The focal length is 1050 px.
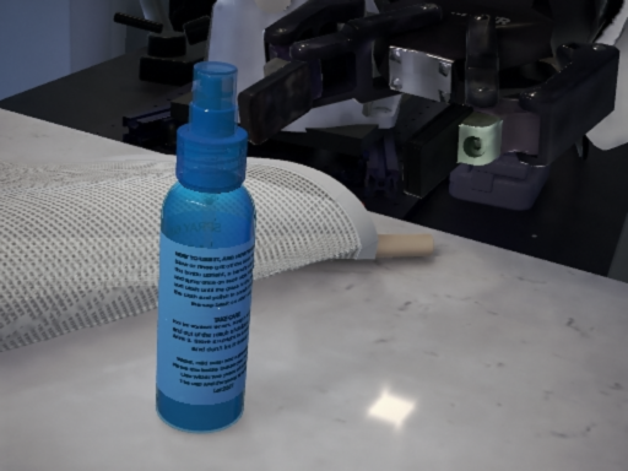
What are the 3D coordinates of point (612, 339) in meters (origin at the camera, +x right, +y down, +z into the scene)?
(0.128, 0.044, 0.448)

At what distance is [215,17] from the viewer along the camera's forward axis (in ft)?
2.909

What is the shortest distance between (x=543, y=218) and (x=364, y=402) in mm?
485

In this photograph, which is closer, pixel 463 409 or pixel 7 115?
pixel 463 409

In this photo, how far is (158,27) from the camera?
1.080 meters

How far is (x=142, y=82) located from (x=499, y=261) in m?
0.689

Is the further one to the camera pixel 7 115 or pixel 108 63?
pixel 108 63

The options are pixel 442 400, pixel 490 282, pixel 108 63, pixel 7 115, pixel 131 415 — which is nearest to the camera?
pixel 131 415

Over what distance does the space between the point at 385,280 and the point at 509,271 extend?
2.54 inches

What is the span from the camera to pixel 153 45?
3.669 ft

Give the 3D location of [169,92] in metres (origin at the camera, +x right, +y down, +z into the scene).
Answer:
(-0.144, -0.143, 1.048)

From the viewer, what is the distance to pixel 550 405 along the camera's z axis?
0.395 m

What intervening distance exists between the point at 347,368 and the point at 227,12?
0.521m

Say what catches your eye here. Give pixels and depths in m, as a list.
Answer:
- blue bottle (189, 380): 0.348 m

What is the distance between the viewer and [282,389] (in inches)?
15.33

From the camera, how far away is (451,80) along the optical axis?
419 millimetres

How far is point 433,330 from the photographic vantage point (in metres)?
0.442

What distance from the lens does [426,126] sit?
0.368 metres
